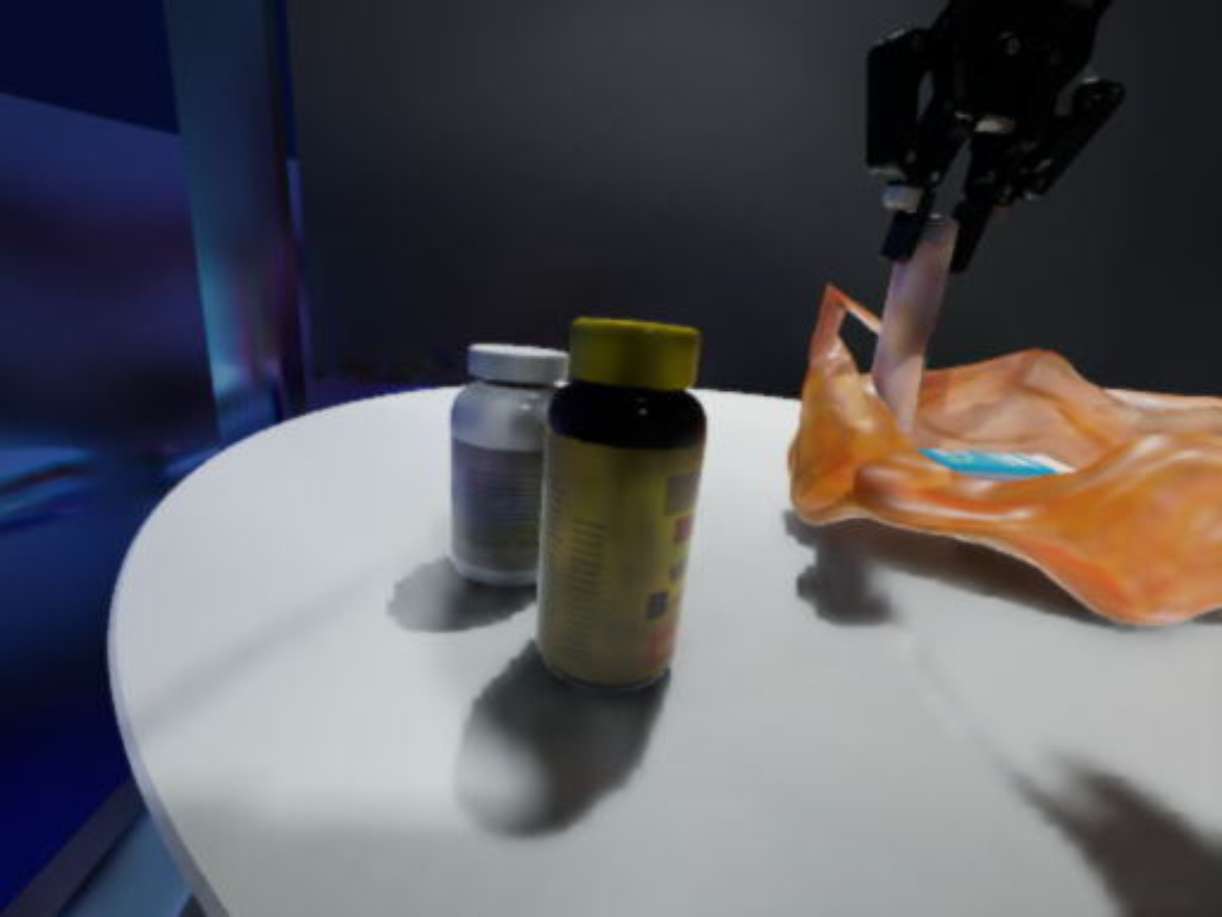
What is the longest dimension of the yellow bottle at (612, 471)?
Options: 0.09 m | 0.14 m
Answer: 0.09 m
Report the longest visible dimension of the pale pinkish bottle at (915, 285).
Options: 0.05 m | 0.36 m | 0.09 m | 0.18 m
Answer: 0.09 m
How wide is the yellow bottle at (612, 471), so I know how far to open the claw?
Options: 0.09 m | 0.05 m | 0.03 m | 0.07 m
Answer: 0.05 m
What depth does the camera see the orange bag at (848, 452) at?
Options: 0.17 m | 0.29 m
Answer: 0.29 m
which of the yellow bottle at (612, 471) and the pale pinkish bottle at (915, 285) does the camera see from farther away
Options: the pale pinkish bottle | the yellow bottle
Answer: the pale pinkish bottle
